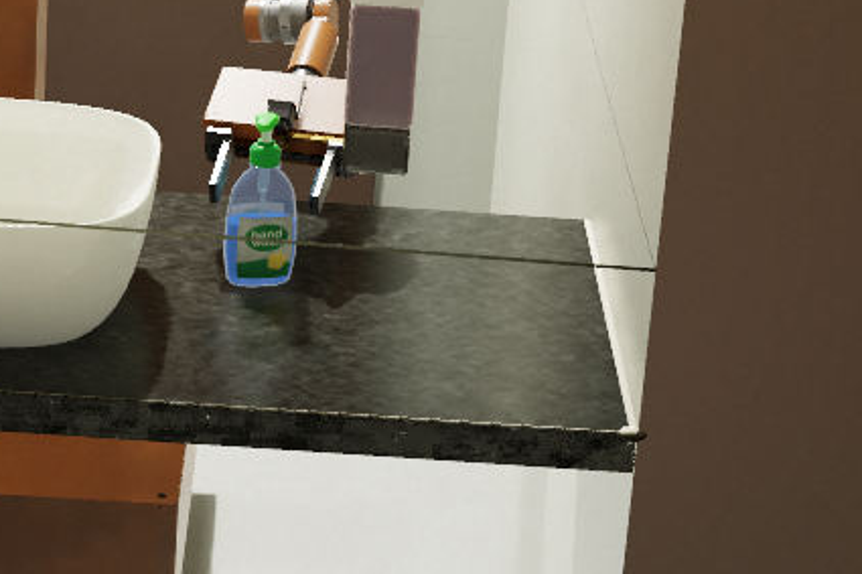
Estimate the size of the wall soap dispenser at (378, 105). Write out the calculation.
True size ≈ 14.2 cm
Opposite edges: (374, 174), (386, 6)
Size in pixels = √((386 − 374)² + (174 − 6)²) = 168 px
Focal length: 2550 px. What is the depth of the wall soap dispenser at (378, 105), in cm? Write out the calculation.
Depth = focal length × true size / size in pixels = 2550 × 14.2 / 168 = 215.5 cm
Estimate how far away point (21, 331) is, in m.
2.220
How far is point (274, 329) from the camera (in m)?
2.320
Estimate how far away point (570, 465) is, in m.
2.170
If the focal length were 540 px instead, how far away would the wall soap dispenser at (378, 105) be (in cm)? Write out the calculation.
Depth = focal length × true size / size in pixels = 540 × 14.2 / 168 = 45.6 cm
